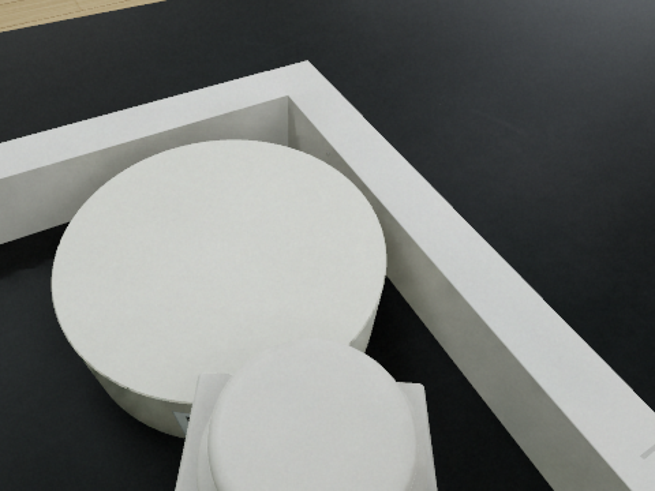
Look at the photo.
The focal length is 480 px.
measured depth of pixel [530, 10]	319 millimetres
range to pixel [12, 490]	127 millimetres
pixel [209, 124] vs pixel [258, 266] nearer	pixel [258, 266]
Euclidean distance pixel [14, 134] to pixel [580, 0]	350 millimetres
pixel [14, 134] depth	218 millimetres
pixel [12, 490] / pixel [209, 124] distance	135 millimetres
